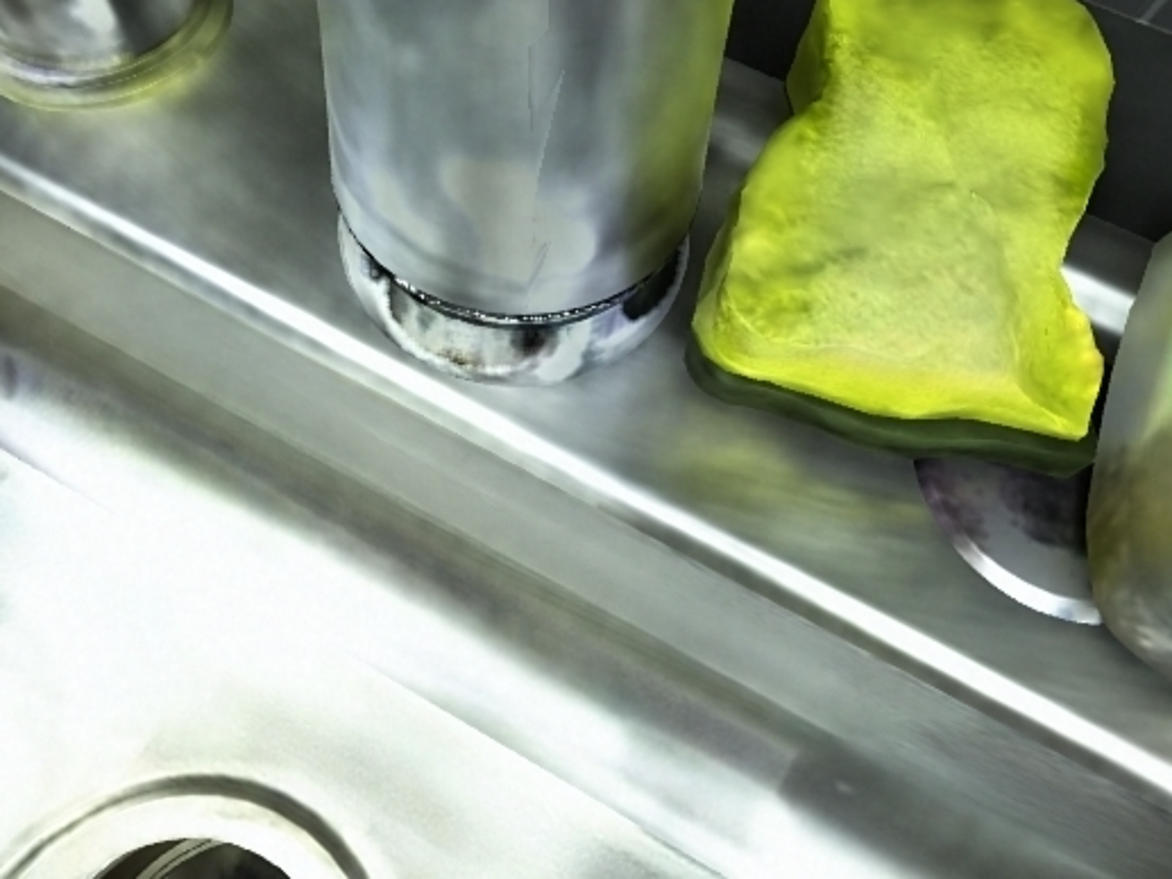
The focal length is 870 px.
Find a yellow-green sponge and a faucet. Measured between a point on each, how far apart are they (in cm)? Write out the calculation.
Yellow-green sponge: pixel (946, 318), depth ≈ 12.9 cm
Faucet: pixel (395, 311), depth ≈ 14.2 cm
Offset across the image ≈ 8.4 cm
Depth offset = 14.2 - 12.9 = 1.3 cm
Total distance = √(offset across the image² + depth offset²) = √(8.4² + 1.3²) = 8.5 cm
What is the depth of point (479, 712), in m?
0.237
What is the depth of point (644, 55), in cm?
9.5
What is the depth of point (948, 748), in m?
0.164
